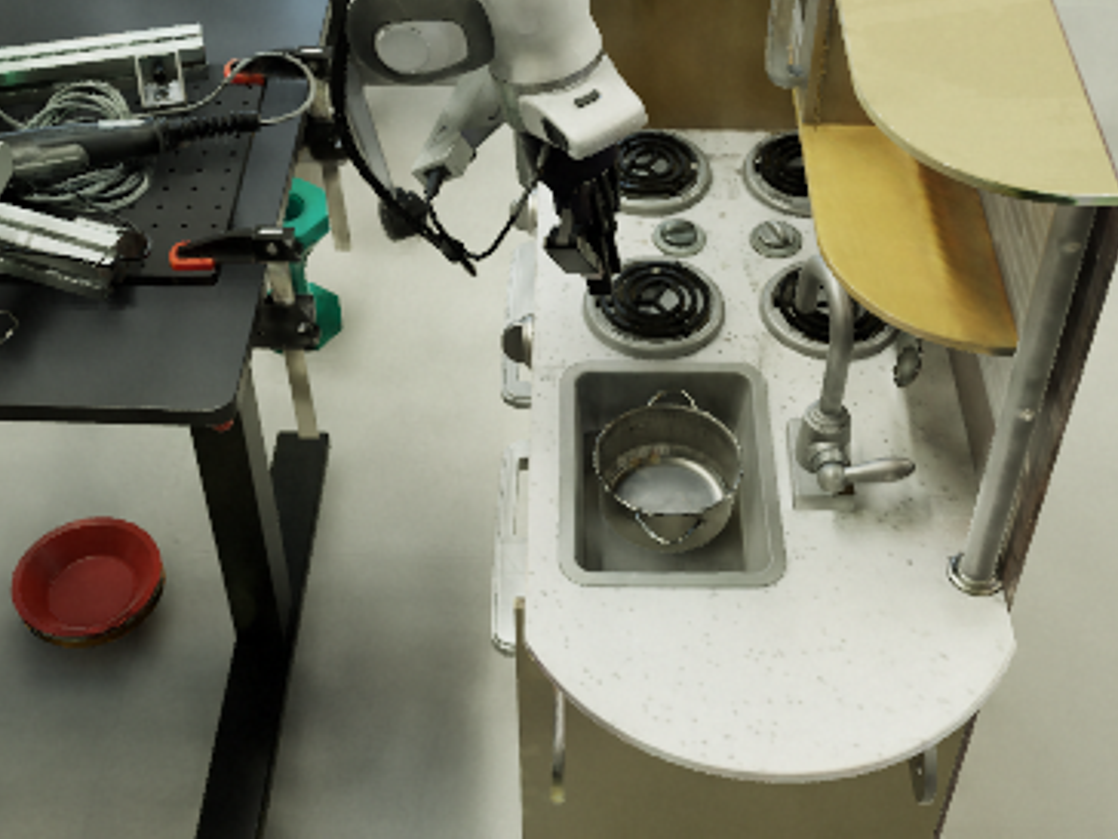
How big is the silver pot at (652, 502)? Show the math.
Physical span ~ 13.5 cm
Opposite edges: (612, 421), (721, 529)
Span in the image = sqrt((721 - 612)**2 + (529 - 421)**2) = 153 px
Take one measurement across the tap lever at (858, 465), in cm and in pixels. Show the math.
Physical span ~ 7.0 cm
Opposite edges: (817, 474), (902, 457)
Span in the image = sqrt((902 - 817)**2 + (474 - 457)**2) = 87 px
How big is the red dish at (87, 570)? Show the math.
Physical span ~ 17.4 cm
Opposite edges: (13, 576), (159, 576)
Span in the image = 159 - 13 = 146 px
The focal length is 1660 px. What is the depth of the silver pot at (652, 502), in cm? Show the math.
Distance = focal length * physical span / span in the image = 1660 * 13.5 / 153 = 146.5 cm
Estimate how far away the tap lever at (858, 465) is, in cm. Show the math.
Distance = focal length * physical span / span in the image = 1660 * 7.0 / 87 = 133.6 cm
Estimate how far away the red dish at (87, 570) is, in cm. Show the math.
Distance = focal length * physical span / span in the image = 1660 * 17.4 / 146 = 197.8 cm
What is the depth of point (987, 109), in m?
1.104
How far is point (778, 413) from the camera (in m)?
1.474
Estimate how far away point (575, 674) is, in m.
1.271
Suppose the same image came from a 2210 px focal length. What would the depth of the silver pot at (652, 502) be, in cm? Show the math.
Distance = focal length * physical span / span in the image = 2210 * 13.5 / 153 = 195.0 cm
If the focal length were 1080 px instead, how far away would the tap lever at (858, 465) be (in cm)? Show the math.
Distance = focal length * physical span / span in the image = 1080 * 7.0 / 87 = 86.9 cm
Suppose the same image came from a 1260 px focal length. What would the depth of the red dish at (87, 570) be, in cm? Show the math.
Distance = focal length * physical span / span in the image = 1260 * 17.4 / 146 = 150.2 cm
